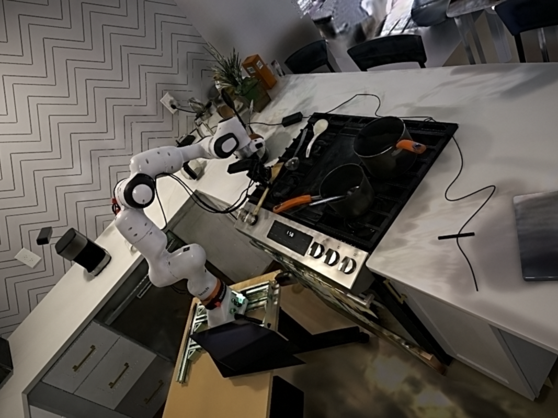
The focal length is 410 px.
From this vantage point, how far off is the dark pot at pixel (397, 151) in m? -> 1.34 m
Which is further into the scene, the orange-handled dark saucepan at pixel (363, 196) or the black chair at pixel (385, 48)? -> the black chair
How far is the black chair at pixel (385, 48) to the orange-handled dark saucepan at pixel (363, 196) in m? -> 1.11 m
